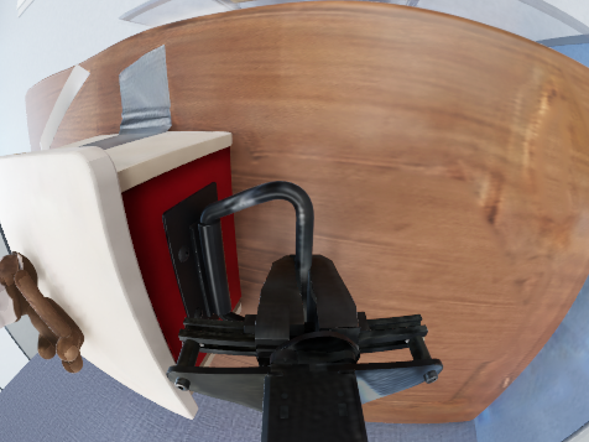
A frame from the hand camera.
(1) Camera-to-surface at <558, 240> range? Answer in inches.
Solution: roughly 4.6 inches
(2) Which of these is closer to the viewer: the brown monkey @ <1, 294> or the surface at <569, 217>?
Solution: the brown monkey @ <1, 294>
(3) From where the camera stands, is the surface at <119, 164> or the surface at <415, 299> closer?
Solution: the surface at <119, 164>
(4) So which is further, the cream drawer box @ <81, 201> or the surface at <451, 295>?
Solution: the surface at <451, 295>
